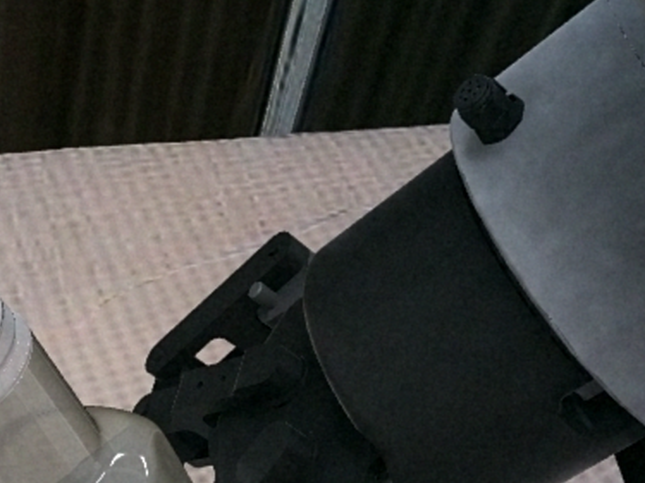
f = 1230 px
Checking: how far is pixel (405, 241) from my camera right now? Use a full sentence. From the lens, pixel (405, 241) is about 25.8 cm away.
Which is the far one, pixel (621, 275) or pixel (386, 110)? Use a full sentence. From the camera's viewpoint, the farther of pixel (621, 275) and pixel (386, 110) is pixel (386, 110).
Pixel (434, 360) or pixel (509, 57): which one is nearer the camera? Use a full sentence. Between pixel (434, 360) and pixel (509, 57), the one more in the foreground is pixel (434, 360).
Is it more than 20 cm from the camera to pixel (248, 409)? True or false? true
What's the range from the camera to pixel (300, 447)? Use a full sentence. In this image, the depth of pixel (300, 447) is roughly 27.9 cm.
how far apart pixel (434, 360) and pixel (386, 110)
Tell me briefly. Straight-line distance, pixel (434, 360) to pixel (386, 110): 83.7 cm.
Give me the direct distance from pixel (300, 447) to pixel (621, 275). Use a full sentence. A string stretched from pixel (300, 447) to pixel (621, 275) would measure 8.8 cm.
How distant is pixel (405, 241) from pixel (509, 57)? Use a full sentence. The straight-line distance between pixel (509, 57) and pixel (405, 241) is 77.2 cm.
